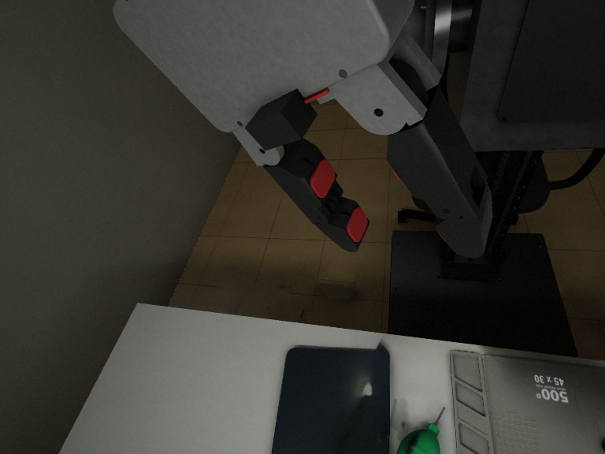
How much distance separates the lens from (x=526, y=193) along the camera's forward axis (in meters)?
1.159

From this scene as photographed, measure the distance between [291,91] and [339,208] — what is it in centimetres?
16.4

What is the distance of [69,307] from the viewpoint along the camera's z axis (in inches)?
49.81

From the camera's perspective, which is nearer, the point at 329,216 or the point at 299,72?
the point at 299,72

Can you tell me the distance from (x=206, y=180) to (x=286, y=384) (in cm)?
175.1

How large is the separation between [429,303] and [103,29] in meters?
1.696

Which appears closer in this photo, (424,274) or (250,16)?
(250,16)

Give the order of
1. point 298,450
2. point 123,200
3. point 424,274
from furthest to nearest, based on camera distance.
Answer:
point 123,200 > point 424,274 > point 298,450

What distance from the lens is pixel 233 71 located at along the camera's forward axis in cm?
21.9

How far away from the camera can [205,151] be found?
2112 mm

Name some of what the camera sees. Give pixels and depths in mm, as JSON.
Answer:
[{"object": "green air blower bulb", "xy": [424, 445], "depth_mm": 475}]

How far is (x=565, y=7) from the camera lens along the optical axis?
30.1 centimetres

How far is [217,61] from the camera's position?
0.219 meters

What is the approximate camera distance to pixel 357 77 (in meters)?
0.183

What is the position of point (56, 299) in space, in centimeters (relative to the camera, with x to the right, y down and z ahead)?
(-92.0, 27.2, 121.5)

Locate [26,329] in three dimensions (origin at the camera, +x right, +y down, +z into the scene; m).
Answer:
(-0.950, 0.351, 1.119)

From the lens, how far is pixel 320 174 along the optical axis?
0.308 m

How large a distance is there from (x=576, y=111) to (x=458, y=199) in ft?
0.912
